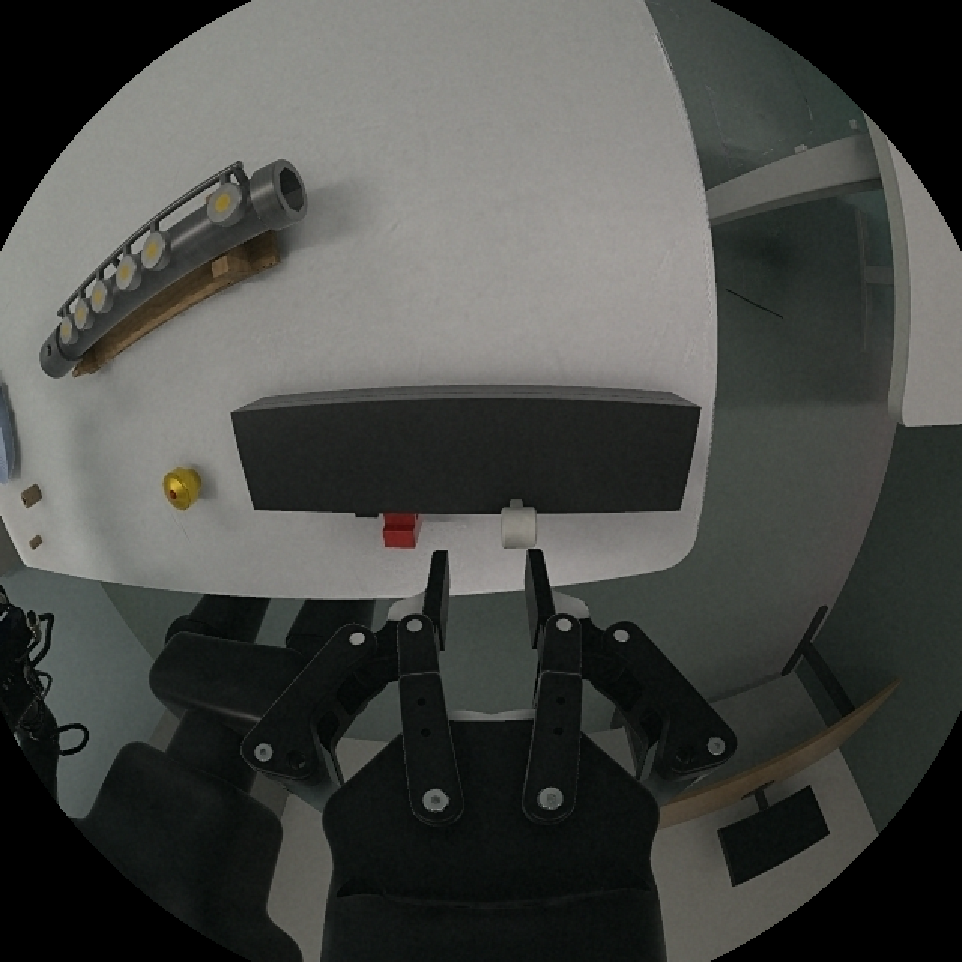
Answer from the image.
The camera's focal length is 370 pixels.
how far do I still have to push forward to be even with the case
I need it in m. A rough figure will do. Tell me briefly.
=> That'd be 0.05 m.
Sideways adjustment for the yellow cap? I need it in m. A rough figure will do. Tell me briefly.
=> From here, 0.23 m to the left.
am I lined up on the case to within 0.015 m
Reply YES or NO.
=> NO
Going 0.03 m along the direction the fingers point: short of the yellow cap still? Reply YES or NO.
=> YES
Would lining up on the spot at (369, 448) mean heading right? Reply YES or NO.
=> NO
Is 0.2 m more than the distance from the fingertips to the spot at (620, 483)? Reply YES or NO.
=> YES
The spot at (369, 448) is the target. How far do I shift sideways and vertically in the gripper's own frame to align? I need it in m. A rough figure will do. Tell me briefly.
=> Go 0.06 m to the left and 0.03 m up.
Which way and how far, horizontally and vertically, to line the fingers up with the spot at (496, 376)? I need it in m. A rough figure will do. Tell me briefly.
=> Approximately 0.01 m to the right and 0.06 m up.
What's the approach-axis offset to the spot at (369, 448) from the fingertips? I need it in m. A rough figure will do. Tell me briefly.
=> Something like 0.05 m.
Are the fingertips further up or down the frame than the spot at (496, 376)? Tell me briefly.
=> In the frame, the fingertips appear further down.
